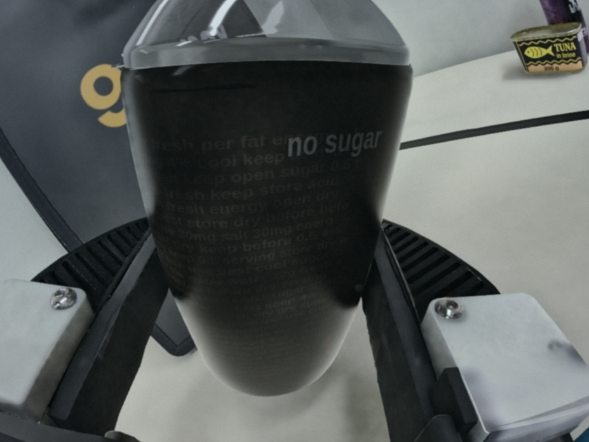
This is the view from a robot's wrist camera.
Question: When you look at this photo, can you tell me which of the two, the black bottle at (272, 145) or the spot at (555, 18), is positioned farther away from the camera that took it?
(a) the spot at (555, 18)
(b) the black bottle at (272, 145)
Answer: (a)

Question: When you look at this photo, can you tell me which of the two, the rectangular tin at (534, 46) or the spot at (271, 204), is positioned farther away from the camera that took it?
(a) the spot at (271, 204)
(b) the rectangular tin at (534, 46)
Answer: (b)

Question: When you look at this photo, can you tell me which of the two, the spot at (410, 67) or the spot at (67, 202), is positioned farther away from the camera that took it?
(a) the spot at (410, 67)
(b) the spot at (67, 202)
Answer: (b)

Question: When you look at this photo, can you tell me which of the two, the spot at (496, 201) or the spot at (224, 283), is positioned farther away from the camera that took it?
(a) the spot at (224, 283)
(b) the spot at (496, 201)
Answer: (b)

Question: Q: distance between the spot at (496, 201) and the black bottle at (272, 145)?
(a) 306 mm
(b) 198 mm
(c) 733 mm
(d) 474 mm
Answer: (b)

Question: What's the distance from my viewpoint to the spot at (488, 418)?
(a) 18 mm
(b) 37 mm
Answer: (b)

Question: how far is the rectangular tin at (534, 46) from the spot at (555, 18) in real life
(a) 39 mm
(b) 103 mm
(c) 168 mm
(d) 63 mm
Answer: (d)

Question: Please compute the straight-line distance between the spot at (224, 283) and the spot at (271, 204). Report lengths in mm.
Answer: 22 mm

